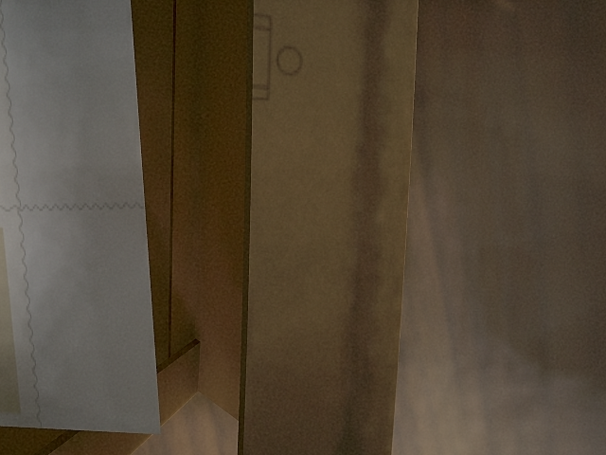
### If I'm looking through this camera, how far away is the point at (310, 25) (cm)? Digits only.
7.7

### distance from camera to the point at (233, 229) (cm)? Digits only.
13.0

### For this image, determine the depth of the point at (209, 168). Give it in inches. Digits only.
5.5

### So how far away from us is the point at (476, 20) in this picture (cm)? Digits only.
13.3

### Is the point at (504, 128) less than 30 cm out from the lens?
yes

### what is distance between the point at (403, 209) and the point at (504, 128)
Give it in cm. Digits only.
5.9

